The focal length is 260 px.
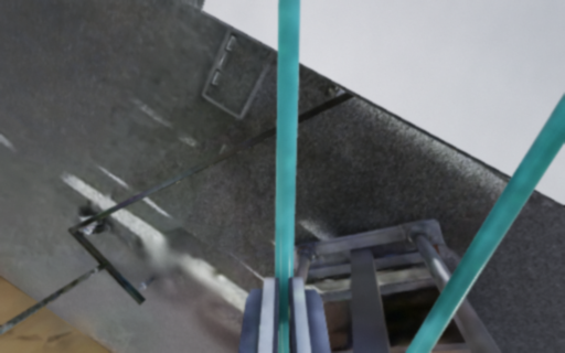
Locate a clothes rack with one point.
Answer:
[254, 140]

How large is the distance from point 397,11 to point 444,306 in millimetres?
277

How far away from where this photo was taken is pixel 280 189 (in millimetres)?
103

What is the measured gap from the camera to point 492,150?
276 mm

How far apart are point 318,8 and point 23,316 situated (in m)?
1.378

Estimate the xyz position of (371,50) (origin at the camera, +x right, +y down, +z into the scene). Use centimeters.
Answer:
(9.6, -13.7, 28.0)

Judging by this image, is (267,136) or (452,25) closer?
(452,25)

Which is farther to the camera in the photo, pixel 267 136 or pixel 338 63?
pixel 267 136

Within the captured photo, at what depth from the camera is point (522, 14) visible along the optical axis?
24.4cm

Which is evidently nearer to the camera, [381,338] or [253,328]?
[253,328]

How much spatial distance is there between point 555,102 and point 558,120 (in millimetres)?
231

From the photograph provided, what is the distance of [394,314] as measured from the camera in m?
0.906

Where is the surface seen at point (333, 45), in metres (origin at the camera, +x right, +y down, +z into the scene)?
(0.057, -0.145, 0.287)

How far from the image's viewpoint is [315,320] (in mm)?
98

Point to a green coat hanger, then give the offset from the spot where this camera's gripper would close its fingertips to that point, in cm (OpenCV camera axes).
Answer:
(489,239), offset (8.5, -2.5, -1.0)

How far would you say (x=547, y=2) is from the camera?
238mm

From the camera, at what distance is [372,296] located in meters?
0.761

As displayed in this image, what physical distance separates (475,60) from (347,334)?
916 mm

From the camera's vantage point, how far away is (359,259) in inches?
37.96
